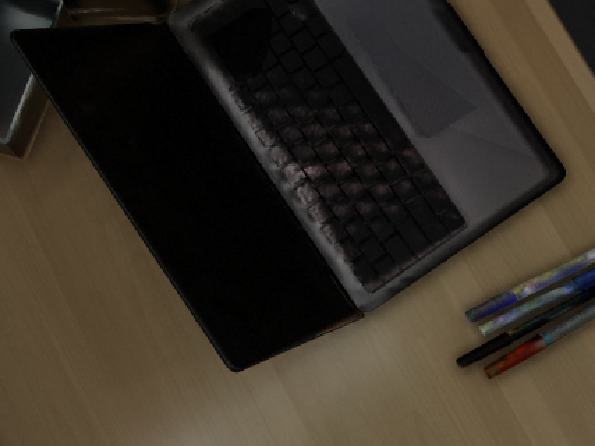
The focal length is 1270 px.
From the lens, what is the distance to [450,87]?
3.634ft

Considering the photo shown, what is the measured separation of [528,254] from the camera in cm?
109.1

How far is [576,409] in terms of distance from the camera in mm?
1069

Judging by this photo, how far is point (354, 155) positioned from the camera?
1.09 meters

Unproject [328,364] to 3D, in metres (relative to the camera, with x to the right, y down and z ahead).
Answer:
(0.025, 0.118, 1.078)

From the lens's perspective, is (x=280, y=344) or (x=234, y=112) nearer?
(x=280, y=344)

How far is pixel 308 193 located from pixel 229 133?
8.6 centimetres

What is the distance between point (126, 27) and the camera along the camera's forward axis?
107.0cm

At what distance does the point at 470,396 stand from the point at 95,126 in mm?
385

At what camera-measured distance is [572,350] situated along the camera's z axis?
1.08 metres

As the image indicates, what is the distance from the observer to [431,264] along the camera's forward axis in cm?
107.9

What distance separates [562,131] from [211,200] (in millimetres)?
317

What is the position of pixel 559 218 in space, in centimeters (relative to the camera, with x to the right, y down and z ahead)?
(22.0, -0.5, 109.6)

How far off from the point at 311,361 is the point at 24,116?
1.047ft

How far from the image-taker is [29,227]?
1.10m

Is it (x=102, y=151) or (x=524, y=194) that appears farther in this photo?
(x=524, y=194)
